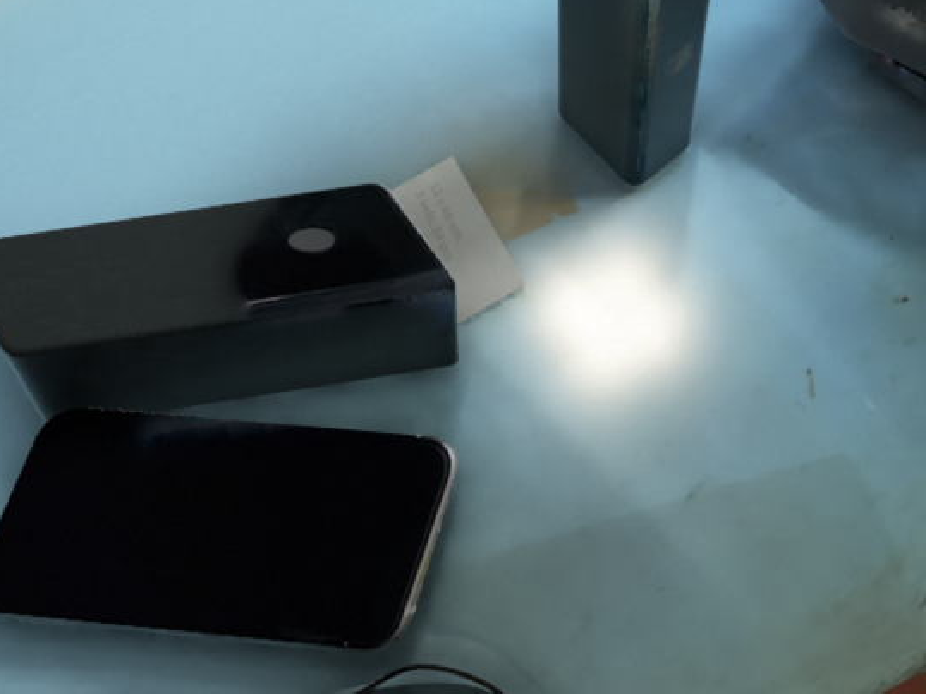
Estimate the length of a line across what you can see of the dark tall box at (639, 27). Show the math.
Actual size ≈ 5.5 cm
Edge pixels: (558, 27), (705, 27)
Size in the image = 705 − 558 = 147 px
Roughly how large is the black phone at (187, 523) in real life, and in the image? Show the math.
Actual size ≈ 14.9 cm
Edge pixels: (5, 505), (432, 548)
Size in the image = √((432 − 5)² + (548 − 505)²) = 429 px
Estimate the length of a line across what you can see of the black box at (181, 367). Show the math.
Actual size ≈ 15.3 cm
Edge pixels: (24, 388), (456, 331)
Size in the image = √((456 − 24)² + (388 − 331)²) = 436 px
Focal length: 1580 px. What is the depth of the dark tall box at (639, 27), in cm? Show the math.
Depth = focal length × actual size ÷ size in the image = 1580 × 5.5 ÷ 147 = 59.1 cm
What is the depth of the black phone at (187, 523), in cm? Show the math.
Depth = focal length × actual size ÷ size in the image = 1580 × 14.9 ÷ 429 = 54.9 cm
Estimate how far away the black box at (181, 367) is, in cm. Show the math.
Depth = focal length × actual size ÷ size in the image = 1580 × 15.3 ÷ 436 = 55.4 cm
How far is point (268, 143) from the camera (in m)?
0.635
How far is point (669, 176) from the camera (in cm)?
61.1
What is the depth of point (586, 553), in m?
0.544
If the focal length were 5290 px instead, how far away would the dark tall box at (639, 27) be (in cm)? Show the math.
Depth = focal length × actual size ÷ size in the image = 5290 × 5.5 ÷ 147 = 197.9 cm
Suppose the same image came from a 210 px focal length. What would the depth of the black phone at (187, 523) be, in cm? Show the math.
Depth = focal length × actual size ÷ size in the image = 210 × 14.9 ÷ 429 = 7.3 cm
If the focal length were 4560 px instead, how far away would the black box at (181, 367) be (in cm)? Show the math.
Depth = focal length × actual size ÷ size in the image = 4560 × 15.3 ÷ 436 = 160.0 cm
